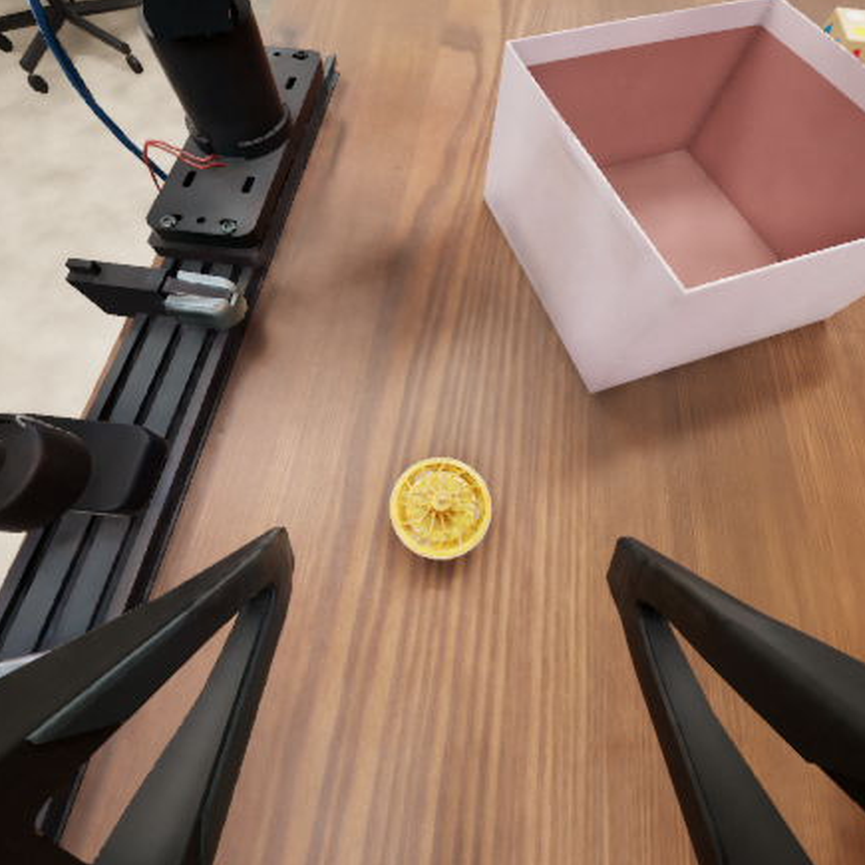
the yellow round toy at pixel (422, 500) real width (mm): 50
